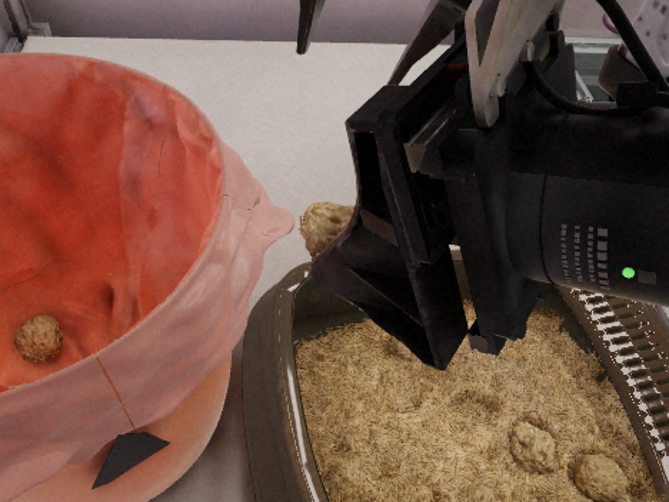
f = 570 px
1. Check: the point at [259, 69] nearer than 40 inches to camera?
(A) No
(B) Yes
B
2. The point at [336, 485] is it farther from camera than the point at [298, 313]?
(A) No
(B) Yes
A
3. Find the distance between the point at [432, 348] and the camera.
(A) 4.6 inches
(B) 13.3 inches
(C) 7.8 inches
C
4. distance camera the point at [155, 438]
(A) 4.5 inches
(B) 12.3 inches
(C) 20.3 inches
(D) 7.4 inches
B
5. Depth of the point at [592, 236] from the viewer?
(A) 3.4 inches
(B) 5.8 inches
(C) 10.2 inches
B
6. Is the point at [548, 436] more than 40 inches from where the picture was taken?
(A) No
(B) Yes
A
